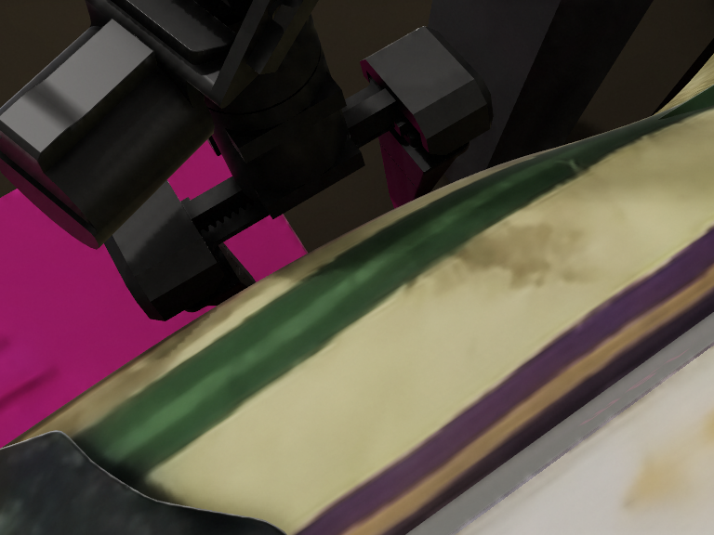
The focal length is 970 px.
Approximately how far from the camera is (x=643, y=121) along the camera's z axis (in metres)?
0.419

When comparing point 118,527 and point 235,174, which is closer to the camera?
point 118,527

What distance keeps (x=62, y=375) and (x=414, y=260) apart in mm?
554

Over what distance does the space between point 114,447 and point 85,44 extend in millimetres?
146

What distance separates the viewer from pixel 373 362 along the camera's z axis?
1.196ft

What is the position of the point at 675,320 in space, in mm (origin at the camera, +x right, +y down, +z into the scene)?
(121, 20, 367)

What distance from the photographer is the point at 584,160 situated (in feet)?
1.295

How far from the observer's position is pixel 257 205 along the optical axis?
1.458ft

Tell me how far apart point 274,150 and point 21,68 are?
3.285ft

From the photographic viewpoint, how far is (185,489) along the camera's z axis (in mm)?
356

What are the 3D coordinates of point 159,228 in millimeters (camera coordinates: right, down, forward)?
(-87, -17, 432)

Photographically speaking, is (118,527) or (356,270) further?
(356,270)

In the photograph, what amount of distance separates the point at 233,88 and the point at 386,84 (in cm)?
14.3

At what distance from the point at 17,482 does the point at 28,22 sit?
1089 millimetres

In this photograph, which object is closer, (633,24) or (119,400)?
(119,400)

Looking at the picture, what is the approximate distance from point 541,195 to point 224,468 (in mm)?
161

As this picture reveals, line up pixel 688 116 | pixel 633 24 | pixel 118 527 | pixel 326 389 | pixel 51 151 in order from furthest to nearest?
pixel 633 24
pixel 688 116
pixel 326 389
pixel 118 527
pixel 51 151

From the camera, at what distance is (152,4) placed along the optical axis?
0.318 metres

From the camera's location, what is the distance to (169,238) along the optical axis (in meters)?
0.428

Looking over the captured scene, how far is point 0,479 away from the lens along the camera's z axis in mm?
346

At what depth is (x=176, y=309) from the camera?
1.433ft

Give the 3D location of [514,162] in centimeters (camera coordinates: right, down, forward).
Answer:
(6.7, -4.5, 41.4)

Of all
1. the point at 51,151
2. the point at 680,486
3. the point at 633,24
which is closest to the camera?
the point at 680,486
